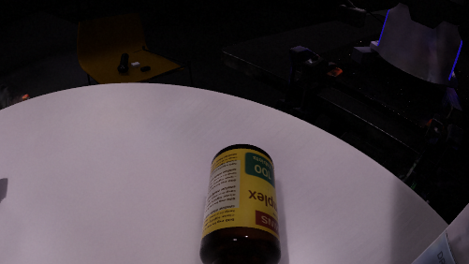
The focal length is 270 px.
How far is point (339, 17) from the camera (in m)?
0.731
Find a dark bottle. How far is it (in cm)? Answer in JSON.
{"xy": [248, 205], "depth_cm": 15.3}
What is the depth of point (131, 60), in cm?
131.0
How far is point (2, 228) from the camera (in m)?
0.180
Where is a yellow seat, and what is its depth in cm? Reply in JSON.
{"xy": [103, 51], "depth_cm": 124.8}
